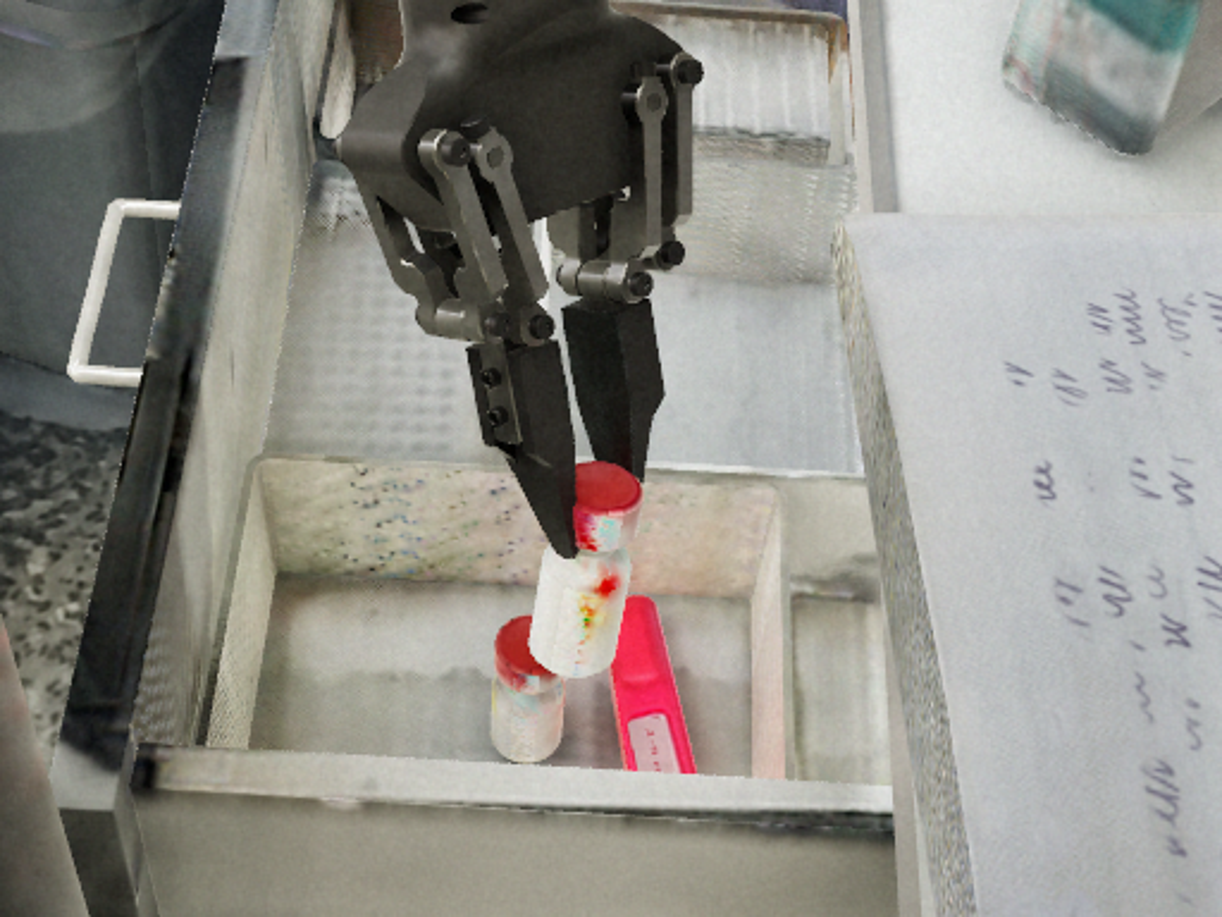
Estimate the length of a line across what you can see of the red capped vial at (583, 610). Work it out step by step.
True size ≈ 2.3 cm
Endpoints: (534, 602), (622, 617)
Size in the image = √((622 - 534)² + (617 - 602)²) = 89 px
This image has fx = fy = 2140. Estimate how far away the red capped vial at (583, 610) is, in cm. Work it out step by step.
Depth = focal length × true size / size in the image = 2140 × 2.3 / 89 = 55.3 cm
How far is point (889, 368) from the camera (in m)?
0.38
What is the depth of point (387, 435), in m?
0.73
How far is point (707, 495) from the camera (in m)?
0.71
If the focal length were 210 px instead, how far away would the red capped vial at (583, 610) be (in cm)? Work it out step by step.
Depth = focal length × true size / size in the image = 210 × 2.3 / 89 = 5.4 cm
